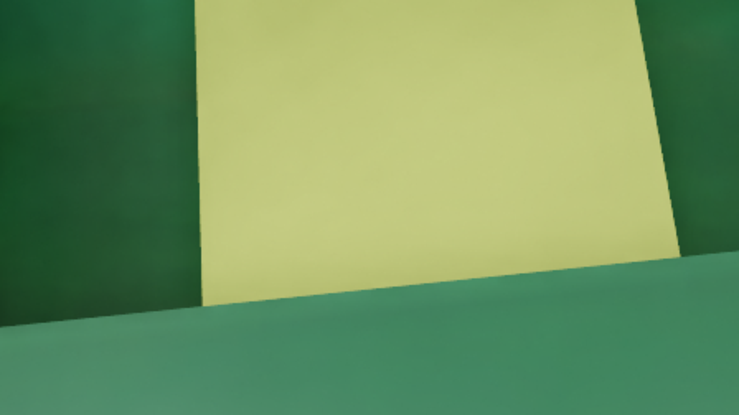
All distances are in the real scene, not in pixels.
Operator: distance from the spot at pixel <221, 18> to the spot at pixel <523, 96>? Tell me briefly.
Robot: It comes to 5.5 centimeters.
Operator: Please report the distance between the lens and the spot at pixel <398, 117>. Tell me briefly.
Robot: About 19.3 centimeters from the camera.
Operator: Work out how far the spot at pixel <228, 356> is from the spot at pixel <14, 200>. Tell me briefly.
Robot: Somewhere around 9.4 centimeters.
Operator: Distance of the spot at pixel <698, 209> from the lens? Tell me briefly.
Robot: Estimated at 18.6 centimeters.
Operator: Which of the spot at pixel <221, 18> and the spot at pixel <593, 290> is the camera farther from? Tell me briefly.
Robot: The spot at pixel <221, 18> is more distant.
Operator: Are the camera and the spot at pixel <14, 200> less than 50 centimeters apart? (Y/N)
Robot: Y
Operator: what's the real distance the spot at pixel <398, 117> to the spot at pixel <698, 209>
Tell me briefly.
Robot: Just about 5.1 centimeters.
